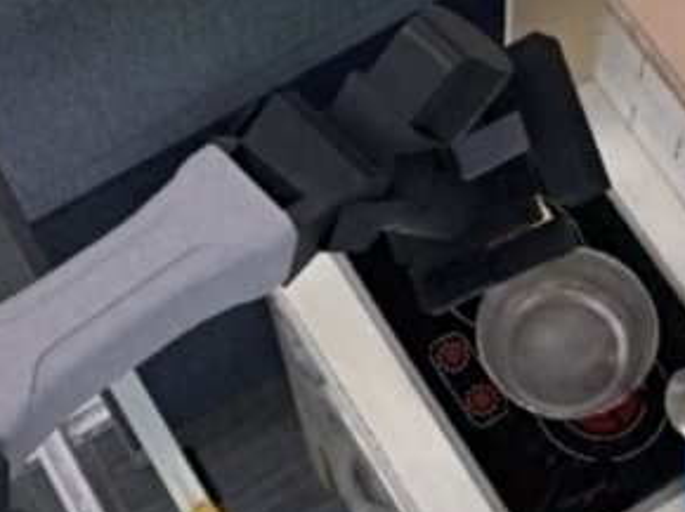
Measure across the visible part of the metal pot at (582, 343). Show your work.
True size ≈ 12.0 cm
Opposite edges: (491, 378), (651, 298)
Size in the image = √((651 - 491)² + (378 - 298)²) = 179 px
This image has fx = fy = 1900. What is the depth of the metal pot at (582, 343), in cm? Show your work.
Distance = focal length × true size / size in the image = 1900 × 12.0 / 179 = 127.4 cm
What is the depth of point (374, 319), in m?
1.309
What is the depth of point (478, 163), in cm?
102.5
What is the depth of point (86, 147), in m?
1.463
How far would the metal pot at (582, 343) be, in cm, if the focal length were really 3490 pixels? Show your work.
Distance = focal length × true size / size in the image = 3490 × 12.0 / 179 = 234.0 cm
